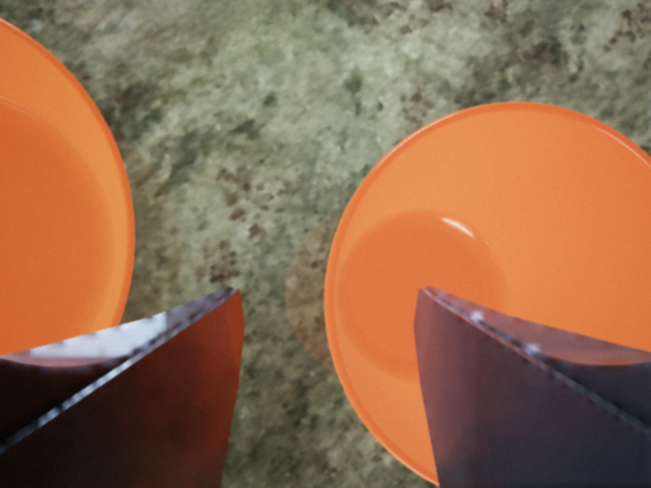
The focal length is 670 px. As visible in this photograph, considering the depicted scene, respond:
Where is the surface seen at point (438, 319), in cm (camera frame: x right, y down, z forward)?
(1.8, 1.2, 10.4)

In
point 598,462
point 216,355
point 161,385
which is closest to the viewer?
point 598,462

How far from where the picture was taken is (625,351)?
65mm

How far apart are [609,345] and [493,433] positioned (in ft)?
0.06

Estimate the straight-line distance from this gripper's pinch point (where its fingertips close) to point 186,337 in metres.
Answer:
0.05

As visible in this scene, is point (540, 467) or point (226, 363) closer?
point (540, 467)

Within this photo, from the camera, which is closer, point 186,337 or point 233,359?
point 186,337

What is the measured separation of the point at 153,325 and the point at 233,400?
0.137ft

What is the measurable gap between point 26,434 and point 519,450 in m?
0.05

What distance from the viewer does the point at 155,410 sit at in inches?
2.76

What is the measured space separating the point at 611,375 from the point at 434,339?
0.194 feet

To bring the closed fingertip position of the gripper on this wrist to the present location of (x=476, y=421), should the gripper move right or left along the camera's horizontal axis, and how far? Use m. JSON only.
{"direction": "right", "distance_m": 0.018}

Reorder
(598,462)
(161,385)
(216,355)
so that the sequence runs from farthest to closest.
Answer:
1. (216,355)
2. (161,385)
3. (598,462)

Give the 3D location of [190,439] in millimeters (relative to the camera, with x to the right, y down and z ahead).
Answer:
(-18, 26, 87)

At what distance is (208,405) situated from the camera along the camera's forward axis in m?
0.10

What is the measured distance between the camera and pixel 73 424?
4.9cm

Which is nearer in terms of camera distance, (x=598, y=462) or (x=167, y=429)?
(x=598, y=462)

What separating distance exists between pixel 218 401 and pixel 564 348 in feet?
0.19

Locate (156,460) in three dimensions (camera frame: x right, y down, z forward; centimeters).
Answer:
(-1.8, 2.3, 7.1)

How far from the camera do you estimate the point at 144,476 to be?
0.07 m

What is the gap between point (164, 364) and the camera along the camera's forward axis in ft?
0.24

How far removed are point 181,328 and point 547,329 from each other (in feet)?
0.14

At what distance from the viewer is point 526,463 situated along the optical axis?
6.5 centimetres

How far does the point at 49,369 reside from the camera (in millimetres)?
47

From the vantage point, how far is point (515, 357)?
0.221 feet

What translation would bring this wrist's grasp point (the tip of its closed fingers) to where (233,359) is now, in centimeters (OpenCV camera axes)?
(-1.7, 0.8, -1.2)
